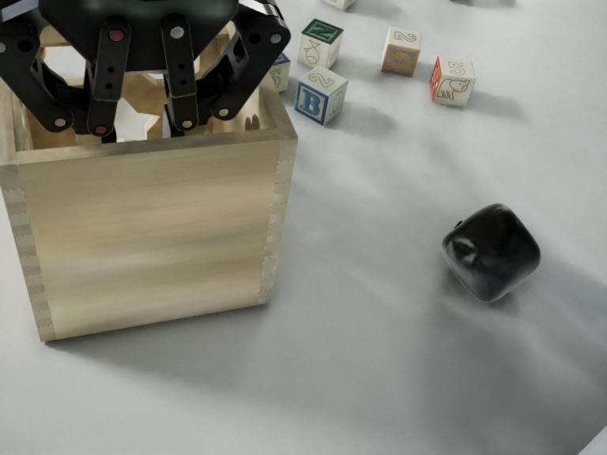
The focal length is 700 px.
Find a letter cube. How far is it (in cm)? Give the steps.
Position in the image: (404, 40)
Edge pixels: (396, 74), (405, 29)
Size in the image = sqrt((405 - 396)**2 + (74 - 29)**2) = 46 px
Actual size ~ 4.2 cm
Depth = focal length * actual size / size in the image = 700 * 4.2 / 46 = 63.9 cm
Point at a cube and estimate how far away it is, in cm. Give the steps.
Position in the image: (314, 92)
Edge pixels: (308, 117), (332, 71)
Size in the image = sqrt((332 - 308)**2 + (117 - 71)**2) = 52 px
Actual size ~ 4.2 cm
Depth = focal length * actual size / size in the image = 700 * 4.2 / 52 = 56.5 cm
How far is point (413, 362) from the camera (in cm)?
43.2
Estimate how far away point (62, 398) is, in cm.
38.6
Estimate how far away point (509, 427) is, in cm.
41.1
